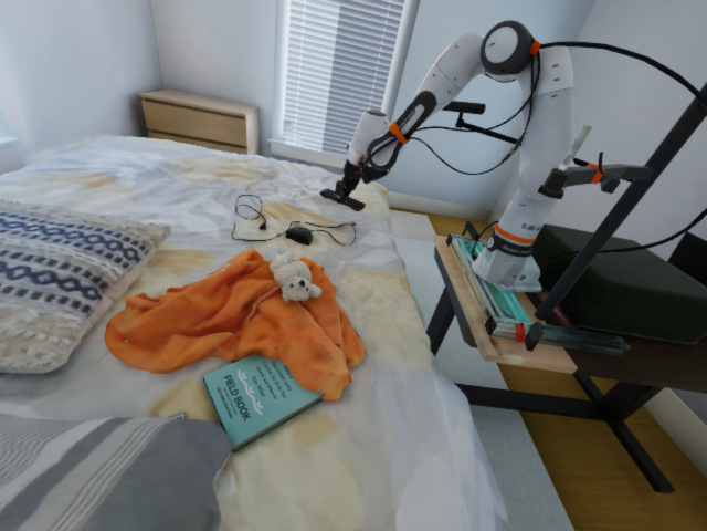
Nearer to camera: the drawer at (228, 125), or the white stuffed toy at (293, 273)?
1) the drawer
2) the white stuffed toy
2
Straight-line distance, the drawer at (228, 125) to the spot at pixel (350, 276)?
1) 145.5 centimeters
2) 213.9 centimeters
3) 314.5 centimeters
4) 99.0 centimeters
2
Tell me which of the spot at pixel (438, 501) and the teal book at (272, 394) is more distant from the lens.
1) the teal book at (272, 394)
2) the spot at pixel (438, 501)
1
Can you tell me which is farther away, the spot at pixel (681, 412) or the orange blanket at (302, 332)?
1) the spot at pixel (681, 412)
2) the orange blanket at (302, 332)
1
